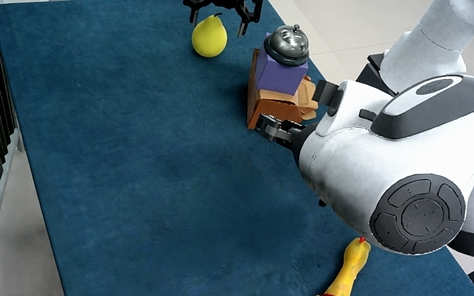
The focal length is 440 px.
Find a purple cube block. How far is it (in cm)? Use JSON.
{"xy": [287, 79], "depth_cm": 76.3}
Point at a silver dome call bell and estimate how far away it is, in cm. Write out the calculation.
Position in the image: (283, 42)
Endpoints: (277, 27), (297, 66)
Span in pixels = sqrt((297 - 277)^2 + (66 - 27)^2) = 44 px
True span: about 7.2 cm
Depth = focal length * true span / span in pixels = 440 * 7.2 / 44 = 72.0 cm
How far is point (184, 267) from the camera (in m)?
0.642
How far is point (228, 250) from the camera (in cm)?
67.7
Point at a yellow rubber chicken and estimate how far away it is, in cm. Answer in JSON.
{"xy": [351, 259], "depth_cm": 68.6}
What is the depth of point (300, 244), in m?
0.715
